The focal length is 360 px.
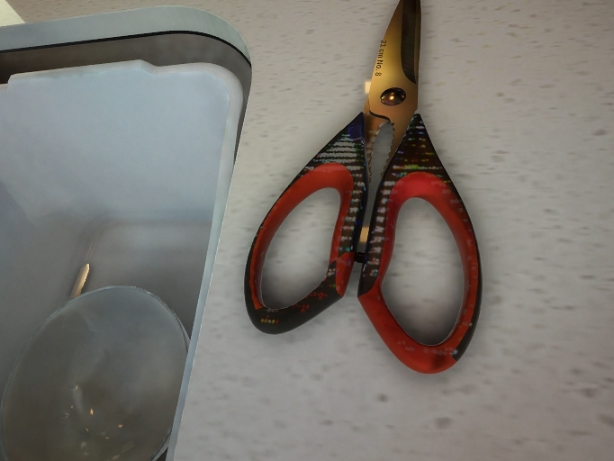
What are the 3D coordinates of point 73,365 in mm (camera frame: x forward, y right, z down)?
(356, -234, 135)

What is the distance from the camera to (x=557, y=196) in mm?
155

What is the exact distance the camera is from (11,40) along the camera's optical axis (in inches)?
12.19

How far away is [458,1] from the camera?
220 millimetres

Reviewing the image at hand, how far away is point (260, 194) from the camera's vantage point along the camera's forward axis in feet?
0.59

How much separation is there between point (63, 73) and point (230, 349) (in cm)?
28.6

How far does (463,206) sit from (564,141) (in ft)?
0.21

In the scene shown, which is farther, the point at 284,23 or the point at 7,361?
the point at 7,361

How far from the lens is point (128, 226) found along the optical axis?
0.46 m

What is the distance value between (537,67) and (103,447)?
43.6 centimetres

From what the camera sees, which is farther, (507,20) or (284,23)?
(284,23)

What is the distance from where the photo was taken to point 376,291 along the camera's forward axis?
5.32 inches

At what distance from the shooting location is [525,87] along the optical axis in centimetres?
18.3

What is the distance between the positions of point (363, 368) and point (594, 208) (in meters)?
0.11

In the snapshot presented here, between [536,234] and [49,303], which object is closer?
[536,234]

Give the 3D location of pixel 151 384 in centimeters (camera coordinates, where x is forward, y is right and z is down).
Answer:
(35.8, -15.6, 15.4)

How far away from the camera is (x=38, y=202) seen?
1.321 feet
